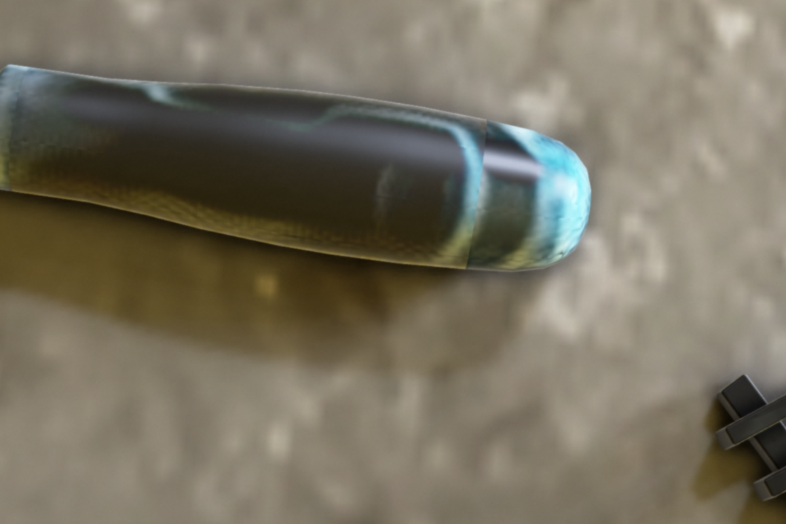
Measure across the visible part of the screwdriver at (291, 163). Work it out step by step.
Physical span ≈ 3.0 cm
Edges: (280, 245), (301, 90)
Apparent span = √((301 − 280)² + (245 − 90)²) = 156 px
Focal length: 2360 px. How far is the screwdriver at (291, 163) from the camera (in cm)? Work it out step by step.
Depth = focal length × physical span / apparent span = 2360 × 3.0 / 156 = 45.4 cm
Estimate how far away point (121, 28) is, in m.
0.47
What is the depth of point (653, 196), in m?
0.47
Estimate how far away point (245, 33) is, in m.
0.47
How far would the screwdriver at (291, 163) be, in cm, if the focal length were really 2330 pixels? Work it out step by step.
Depth = focal length × physical span / apparent span = 2330 × 3.0 / 156 = 44.8 cm
